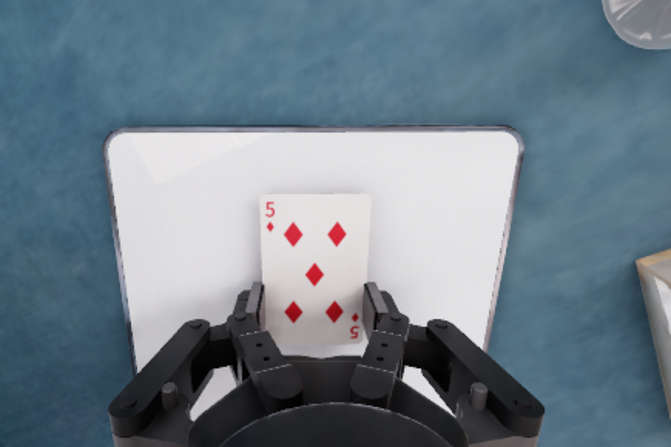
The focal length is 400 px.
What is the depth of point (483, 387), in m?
0.133
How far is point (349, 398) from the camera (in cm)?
12.5
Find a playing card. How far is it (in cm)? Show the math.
Location: (315, 236)
Endpoints: (262, 270), (366, 268)
Span in the image = √((366 - 262)² + (270 - 268)²) = 104 px
Actual span ≈ 5.4 cm
Distance from the camera = focal length · actual span / span in the image = 400 · 5.4 / 104 = 20.8 cm
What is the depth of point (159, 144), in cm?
21.0
